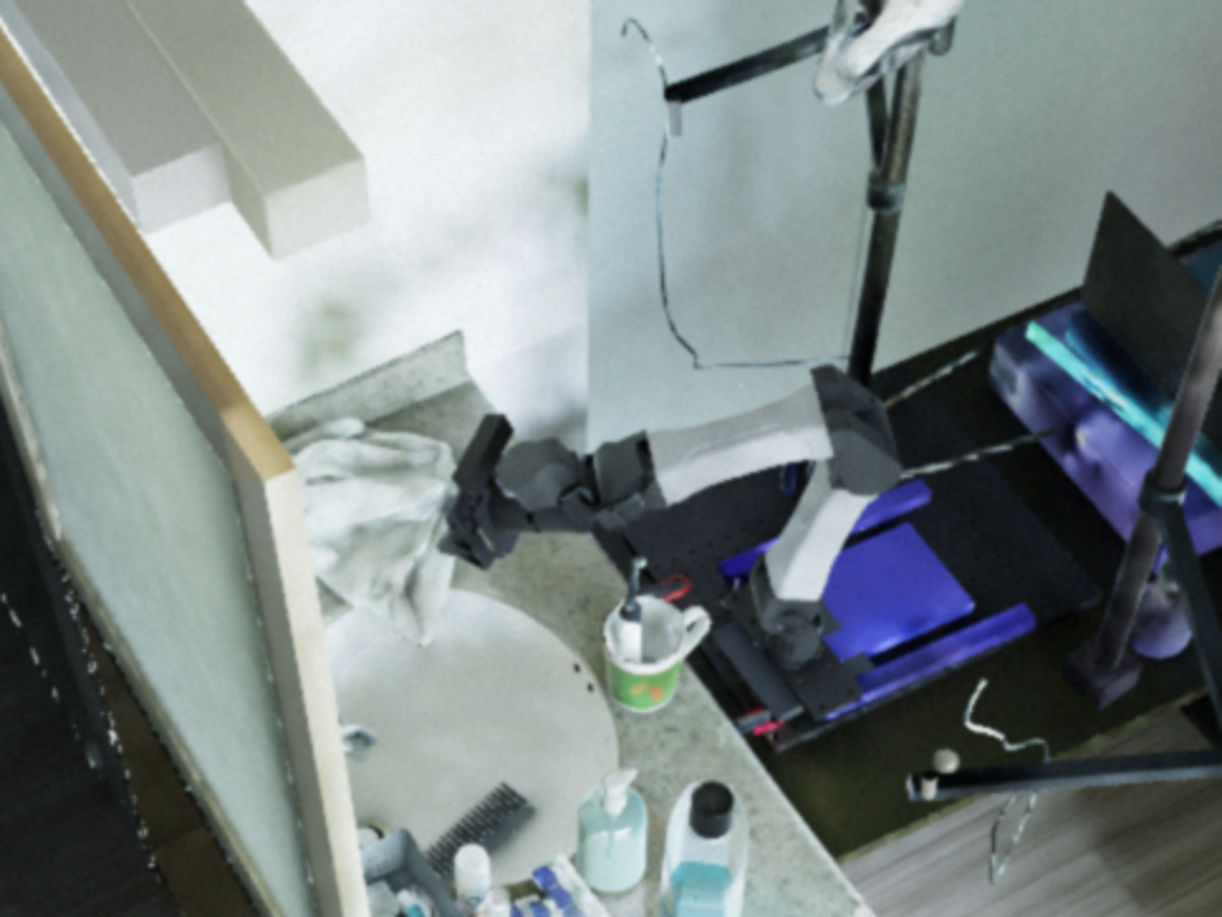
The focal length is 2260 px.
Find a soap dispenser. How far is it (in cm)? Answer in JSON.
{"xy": [607, 814], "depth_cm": 231.1}
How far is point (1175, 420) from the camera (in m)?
2.268
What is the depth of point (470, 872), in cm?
229.7
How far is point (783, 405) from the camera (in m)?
2.318
